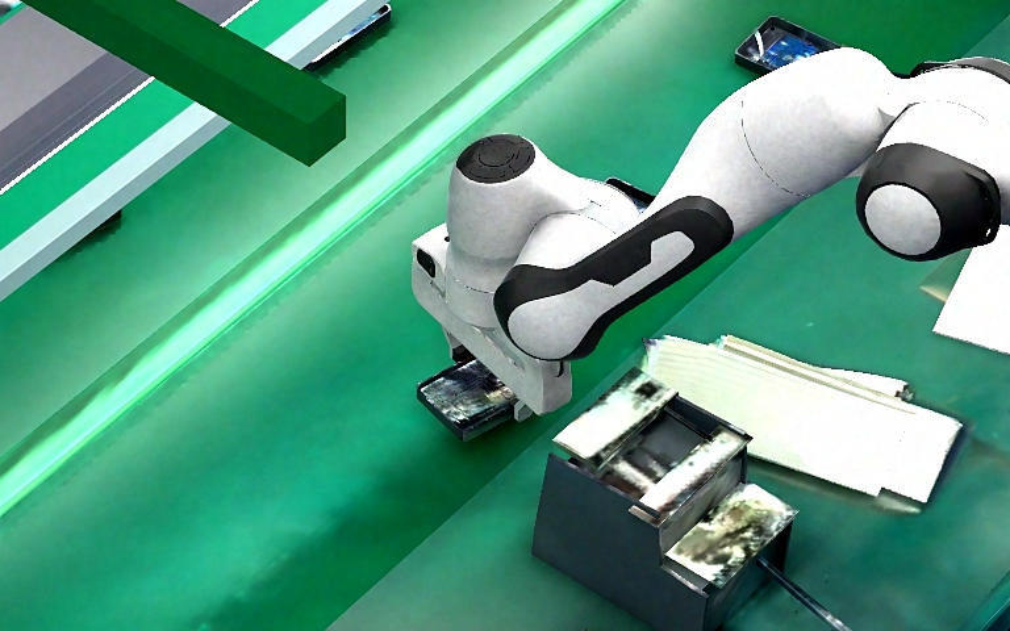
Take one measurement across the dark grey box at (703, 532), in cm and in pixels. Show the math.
Actual span ~ 27.6 cm
Opposite edges: (552, 440), (817, 602)
Span in the image = sqrt((817 - 552)**2 + (602 - 440)**2) = 311 px
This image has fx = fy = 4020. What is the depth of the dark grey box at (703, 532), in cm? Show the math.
Depth = focal length * actual span / span in the image = 4020 * 27.6 / 311 = 356.8 cm
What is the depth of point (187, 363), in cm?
384.7
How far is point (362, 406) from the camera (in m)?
3.812
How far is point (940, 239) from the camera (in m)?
3.281
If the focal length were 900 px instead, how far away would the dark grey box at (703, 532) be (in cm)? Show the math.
Depth = focal length * actual span / span in the image = 900 * 27.6 / 311 = 79.9 cm
